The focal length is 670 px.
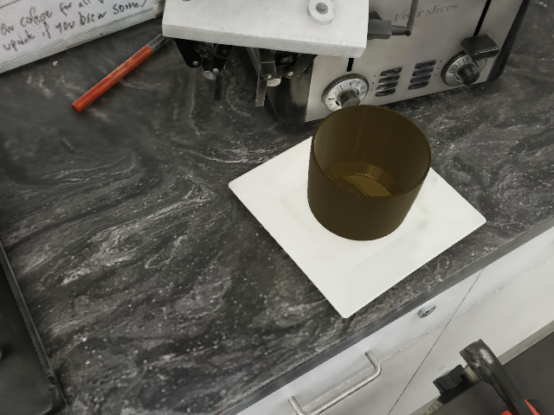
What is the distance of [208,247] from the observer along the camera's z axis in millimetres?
645

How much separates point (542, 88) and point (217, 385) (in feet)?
1.693

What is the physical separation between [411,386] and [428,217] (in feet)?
1.644

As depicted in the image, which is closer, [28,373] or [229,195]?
[28,373]

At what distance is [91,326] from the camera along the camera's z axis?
592 mm

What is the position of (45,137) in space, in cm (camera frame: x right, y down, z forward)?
(-24.8, -7.6, 70.9)

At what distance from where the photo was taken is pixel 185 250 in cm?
64.1

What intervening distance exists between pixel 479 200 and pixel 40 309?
446 mm

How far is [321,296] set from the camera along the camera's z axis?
623mm

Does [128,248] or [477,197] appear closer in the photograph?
[128,248]

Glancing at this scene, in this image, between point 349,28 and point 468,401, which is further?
point 468,401

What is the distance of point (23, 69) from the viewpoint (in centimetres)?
76.2

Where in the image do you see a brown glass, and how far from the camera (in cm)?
(377, 169), 68.6 cm

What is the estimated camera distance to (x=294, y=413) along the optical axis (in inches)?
30.18

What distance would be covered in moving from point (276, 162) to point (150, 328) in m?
0.213

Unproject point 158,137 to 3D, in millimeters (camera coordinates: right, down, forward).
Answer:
(-128, -76, 718)

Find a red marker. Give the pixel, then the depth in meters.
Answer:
(147, 48), 0.776 meters

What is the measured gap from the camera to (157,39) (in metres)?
0.786

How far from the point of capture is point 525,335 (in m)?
1.400
